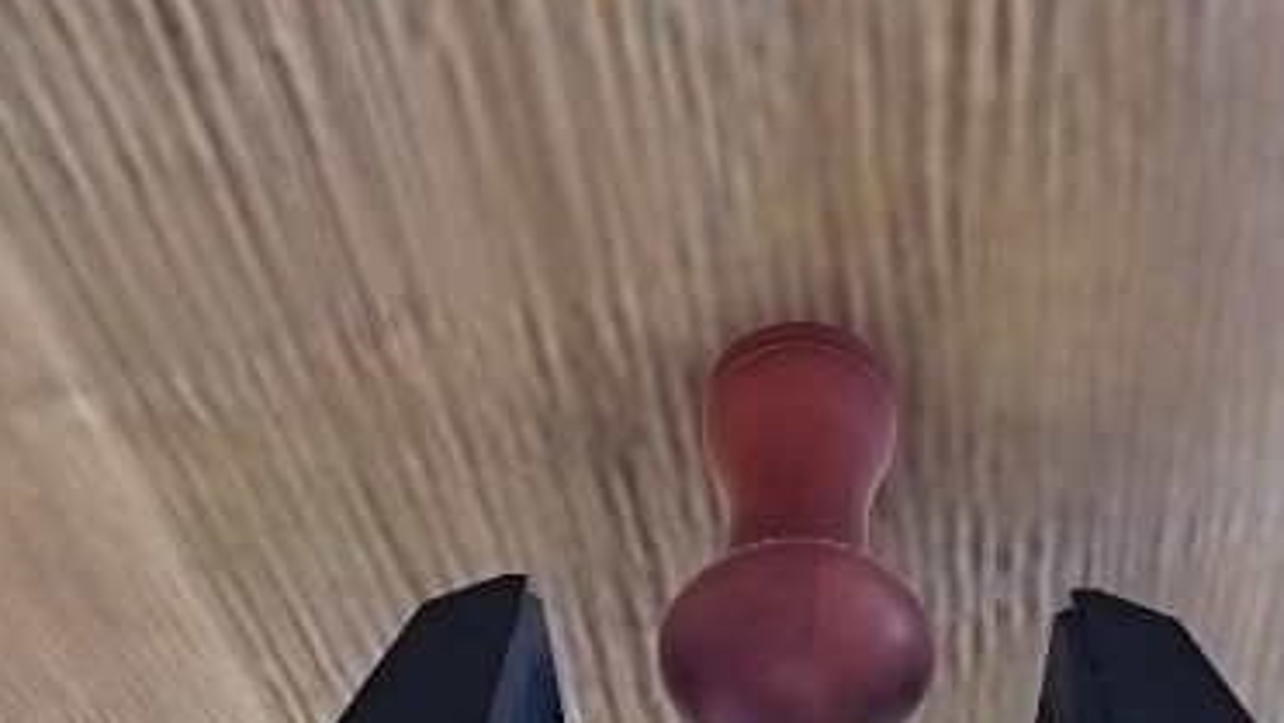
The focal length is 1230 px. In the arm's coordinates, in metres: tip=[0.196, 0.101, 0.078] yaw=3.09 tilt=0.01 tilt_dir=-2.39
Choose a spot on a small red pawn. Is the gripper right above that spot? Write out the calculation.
Small red pawn: pixel (818, 444)
Spot straight below the gripper: (802, 387)
Offset right in the image ≈ 0.002 m
Offset up in the image ≈ 0.008 m, after correcting for the viewing angle (in raw pixels, the point is below the landing spot)
Image right, in the arm's axes = (cos(yaw), sin(yaw)) = (cos(3.09), sin(3.09)) = (-0.999, 0.052)
Image up, in the arm's axes = (-sin(yaw), cos(yaw)) = (-0.052, -0.999)
Move = offset right × image right + offset up × image up = 0.002 × (-0.999, 0.052) + 0.008 × (-0.052, -0.999) = (-0.002, -0.008) m
New position = tip + move = (0.196, 0.101) + (-0.002, -0.008) = (0.194, 0.093) m
Length of the move = √((-0.002)² + (-0.008)²) = 0.008 m
Lined up (within 0.02 m)? 0.008 < 0.02, so yes
